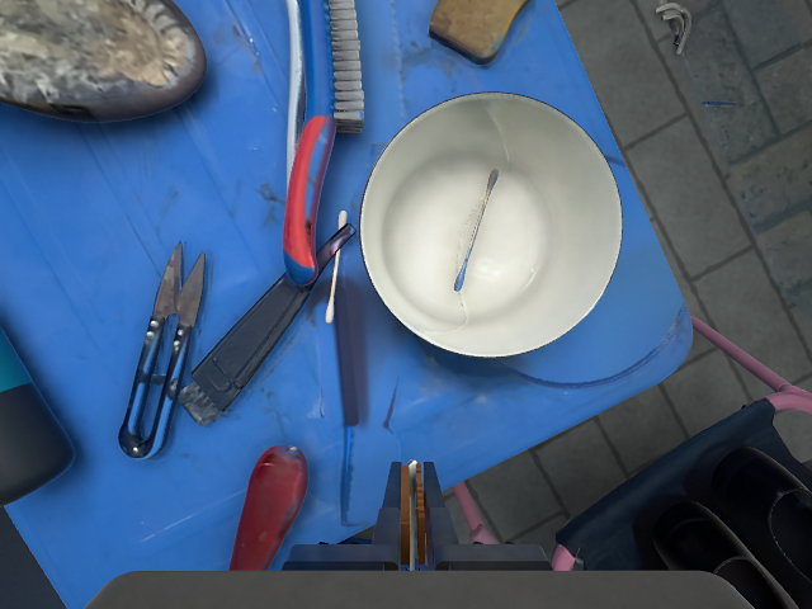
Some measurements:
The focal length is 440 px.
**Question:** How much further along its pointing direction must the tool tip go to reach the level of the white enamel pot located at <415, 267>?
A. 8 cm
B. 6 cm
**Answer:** A.

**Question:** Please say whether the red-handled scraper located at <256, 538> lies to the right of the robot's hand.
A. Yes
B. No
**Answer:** B.

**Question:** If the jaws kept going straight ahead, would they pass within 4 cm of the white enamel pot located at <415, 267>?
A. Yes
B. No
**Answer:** B.

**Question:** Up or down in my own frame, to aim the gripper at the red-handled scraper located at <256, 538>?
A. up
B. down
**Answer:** B.

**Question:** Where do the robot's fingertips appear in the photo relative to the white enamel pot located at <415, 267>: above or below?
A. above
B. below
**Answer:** B.

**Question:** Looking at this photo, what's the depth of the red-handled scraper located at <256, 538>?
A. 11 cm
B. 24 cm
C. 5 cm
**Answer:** B.

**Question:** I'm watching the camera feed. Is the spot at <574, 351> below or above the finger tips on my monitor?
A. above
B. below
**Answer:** A.

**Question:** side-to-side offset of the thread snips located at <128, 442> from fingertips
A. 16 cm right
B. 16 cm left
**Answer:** B.

